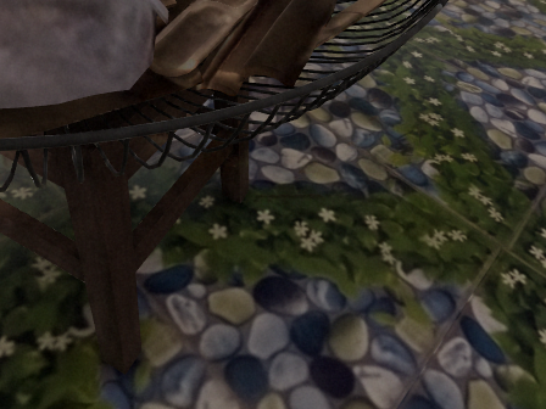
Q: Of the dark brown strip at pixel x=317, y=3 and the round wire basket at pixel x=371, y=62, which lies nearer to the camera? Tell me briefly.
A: I'd say the round wire basket.
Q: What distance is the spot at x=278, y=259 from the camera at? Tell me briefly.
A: Maybe 48.0 cm.
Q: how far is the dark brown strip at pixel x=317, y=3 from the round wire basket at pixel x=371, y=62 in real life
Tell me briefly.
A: Somewhere around 12.2 cm.
